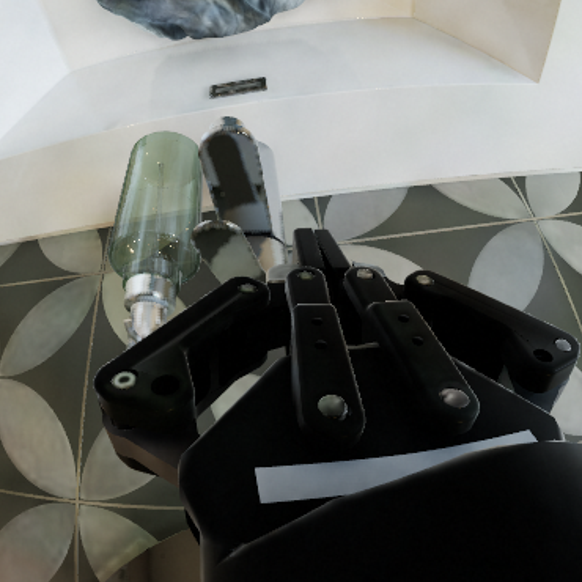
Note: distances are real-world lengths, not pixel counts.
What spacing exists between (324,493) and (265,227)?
23.8 centimetres

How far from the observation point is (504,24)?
296mm

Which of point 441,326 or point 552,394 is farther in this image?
point 441,326

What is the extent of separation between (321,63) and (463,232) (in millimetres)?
206

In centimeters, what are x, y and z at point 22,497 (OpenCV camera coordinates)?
(-22.7, 18.5, 28.6)

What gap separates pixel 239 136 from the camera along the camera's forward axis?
0.744 ft

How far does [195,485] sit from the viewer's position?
6.8cm

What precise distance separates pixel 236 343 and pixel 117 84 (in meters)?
0.350

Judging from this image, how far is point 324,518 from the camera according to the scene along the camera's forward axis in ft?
0.145

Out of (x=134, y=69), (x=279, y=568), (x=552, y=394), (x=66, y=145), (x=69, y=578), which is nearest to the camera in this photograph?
(x=279, y=568)

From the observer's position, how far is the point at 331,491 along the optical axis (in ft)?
0.219

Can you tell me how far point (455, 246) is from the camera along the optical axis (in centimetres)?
37.8

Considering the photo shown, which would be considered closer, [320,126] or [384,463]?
[384,463]

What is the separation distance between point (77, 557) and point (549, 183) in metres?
0.584

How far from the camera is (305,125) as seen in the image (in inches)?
13.59

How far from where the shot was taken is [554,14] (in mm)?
251

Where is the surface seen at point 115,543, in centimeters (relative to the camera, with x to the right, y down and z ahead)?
(-13.1, 19.9, 26.9)
